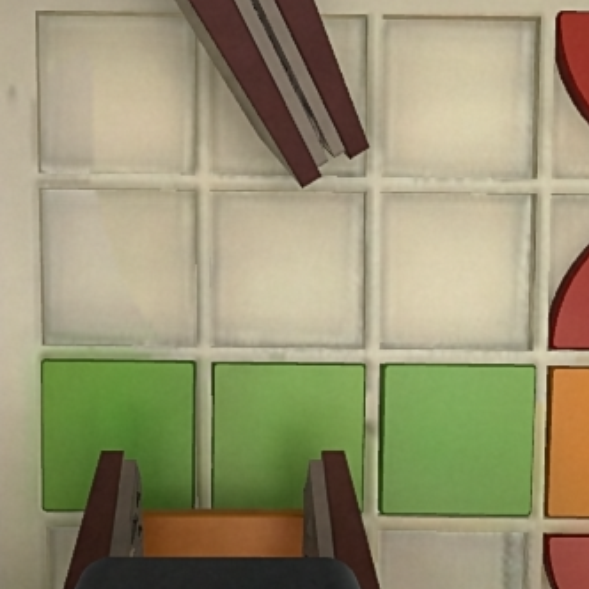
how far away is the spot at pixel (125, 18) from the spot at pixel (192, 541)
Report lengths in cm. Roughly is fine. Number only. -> 9
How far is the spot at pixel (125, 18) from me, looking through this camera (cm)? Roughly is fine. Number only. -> 19
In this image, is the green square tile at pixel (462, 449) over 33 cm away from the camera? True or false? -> false
